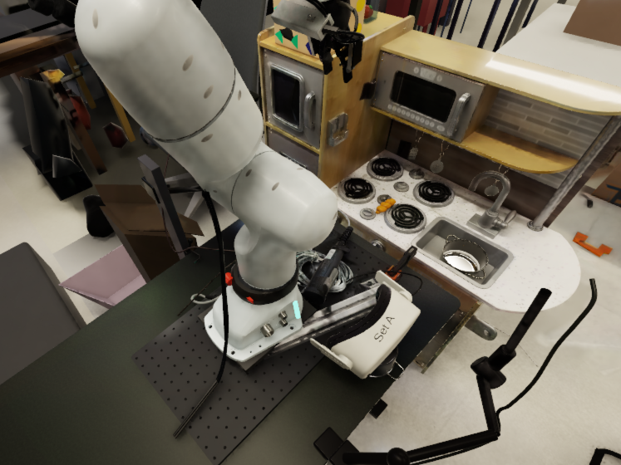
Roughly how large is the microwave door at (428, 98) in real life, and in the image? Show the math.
Real span: about 30.5 cm
Edge pixels: (377, 81), (473, 113)
Apparent span = sqrt((473 - 377)^2 + (113 - 81)^2) = 101 px
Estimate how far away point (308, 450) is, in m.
0.662
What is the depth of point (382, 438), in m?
1.305
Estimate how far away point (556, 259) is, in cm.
104.5
